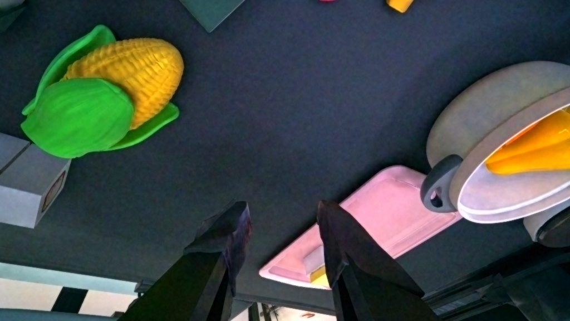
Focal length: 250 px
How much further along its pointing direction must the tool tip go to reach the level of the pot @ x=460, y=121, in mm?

81 millimetres along the approach axis.

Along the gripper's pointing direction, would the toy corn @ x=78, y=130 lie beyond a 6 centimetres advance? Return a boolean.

False

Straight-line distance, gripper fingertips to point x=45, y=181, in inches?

It's 6.0 inches.

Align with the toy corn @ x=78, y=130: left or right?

Looks like left.

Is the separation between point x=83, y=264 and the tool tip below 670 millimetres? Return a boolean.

True

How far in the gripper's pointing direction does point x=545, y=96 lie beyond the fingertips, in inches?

Around 2.3 inches to go.

